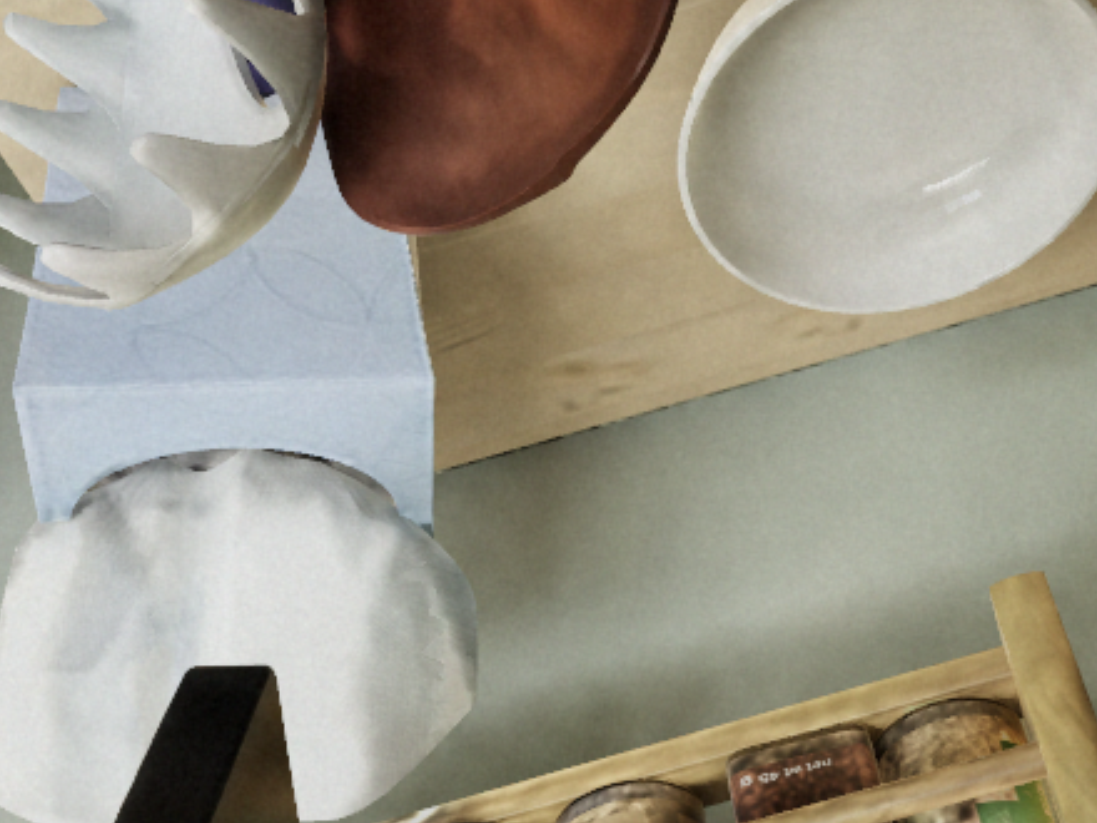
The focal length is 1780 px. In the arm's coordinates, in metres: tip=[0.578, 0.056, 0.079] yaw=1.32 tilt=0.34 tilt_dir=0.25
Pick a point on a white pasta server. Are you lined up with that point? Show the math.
White pasta server: at (180, 98)
Where the gripper would land: (648, 62)
Offset right in the picture ≈ -0.067 m
Offset up in the picture ≈ -0.021 m
Picture right, in the arm's axes = (cos(yaw), sin(yaw)) = (cos(1.32), sin(1.32)) = (0.248, 0.969)
Picture up, in the arm's axes = (-sin(yaw), cos(yaw)) = (-0.969, 0.248)
Move = offset right × picture right + offset up × picture up = -0.067 × (0.248, 0.969) + (-0.021) × (-0.969, 0.248) = (0.004, -0.070) m
New position = tip + move = (0.578, 0.056) + (0.004, -0.070) = (0.582, -0.014) m
Length of the move = √(0.004² + (-0.070)²) = 0.070 m
Lined up (within 0.02 m)? 0.070 ≥ 0.02, so no
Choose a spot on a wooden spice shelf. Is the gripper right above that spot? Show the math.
Wooden spice shelf: at (1070, 719)
Where the gripper would land: (648, 62)
Offset right in the picture ≈ 0.103 m
Offset up in the picture ≈ -0.257 m
Picture right, in the arm's axes = (cos(yaw), sin(yaw)) = (cos(1.32), sin(1.32)) = (0.248, 0.969)
Picture up, in the arm's axes = (-sin(yaw), cos(yaw)) = (-0.969, 0.248)
Move = offset right × picture right + offset up × picture up = 0.103 × (0.248, 0.969) + (-0.257) × (-0.969, 0.248) = (0.275, 0.036) m
New position = tip + move = (0.578, 0.056) + (0.275, 0.036) = (0.853, 0.092) m
Length of the move = √(0.275² + 0.036²) = 0.277 m
Lined up (within 0.02 m)? 0.277 ≥ 0.02, so no
